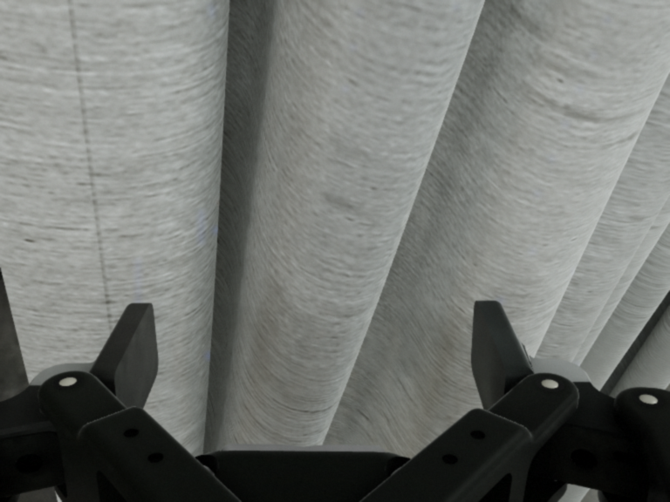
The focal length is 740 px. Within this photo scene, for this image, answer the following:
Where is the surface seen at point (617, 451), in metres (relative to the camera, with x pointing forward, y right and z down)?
(0.146, 0.056, 0.040)

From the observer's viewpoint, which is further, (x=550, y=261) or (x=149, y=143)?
(x=550, y=261)

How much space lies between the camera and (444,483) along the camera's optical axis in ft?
0.386

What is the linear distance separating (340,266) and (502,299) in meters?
0.092

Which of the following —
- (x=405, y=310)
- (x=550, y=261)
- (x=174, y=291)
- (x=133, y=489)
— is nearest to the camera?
(x=133, y=489)

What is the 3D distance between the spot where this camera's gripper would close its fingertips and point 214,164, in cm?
7.7

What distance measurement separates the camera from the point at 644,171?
1.129 ft

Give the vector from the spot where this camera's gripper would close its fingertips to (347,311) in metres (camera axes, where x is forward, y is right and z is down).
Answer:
(0.067, 0.010, 0.004)

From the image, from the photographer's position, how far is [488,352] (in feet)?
0.581

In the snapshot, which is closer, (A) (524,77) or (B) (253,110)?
(A) (524,77)

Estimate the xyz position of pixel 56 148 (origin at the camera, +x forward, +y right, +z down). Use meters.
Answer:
(0.223, -0.085, -0.031)

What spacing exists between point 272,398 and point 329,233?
0.105 m

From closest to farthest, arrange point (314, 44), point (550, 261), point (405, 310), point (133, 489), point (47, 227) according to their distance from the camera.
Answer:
point (133, 489) < point (314, 44) < point (47, 227) < point (550, 261) < point (405, 310)

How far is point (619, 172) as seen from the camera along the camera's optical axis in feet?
0.931

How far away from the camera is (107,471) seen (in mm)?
125

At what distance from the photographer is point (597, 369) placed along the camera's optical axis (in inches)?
30.34

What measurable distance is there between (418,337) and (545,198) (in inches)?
4.98

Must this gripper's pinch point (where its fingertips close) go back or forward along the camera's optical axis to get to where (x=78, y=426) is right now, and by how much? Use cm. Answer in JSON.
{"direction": "back", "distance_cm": 7.3}

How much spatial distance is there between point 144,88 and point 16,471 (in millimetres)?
114

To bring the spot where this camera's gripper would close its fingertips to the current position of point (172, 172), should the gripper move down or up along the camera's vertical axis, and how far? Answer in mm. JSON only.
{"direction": "up", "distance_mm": 44}

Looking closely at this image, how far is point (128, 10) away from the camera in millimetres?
196

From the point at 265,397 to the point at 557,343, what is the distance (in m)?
0.191

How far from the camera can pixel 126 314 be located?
18.5cm

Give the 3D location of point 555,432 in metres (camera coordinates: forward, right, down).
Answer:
(0.149, 0.045, 0.037)

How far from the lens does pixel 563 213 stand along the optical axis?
0.281 m

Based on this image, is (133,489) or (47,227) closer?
(133,489)

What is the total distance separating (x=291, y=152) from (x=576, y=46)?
0.097m
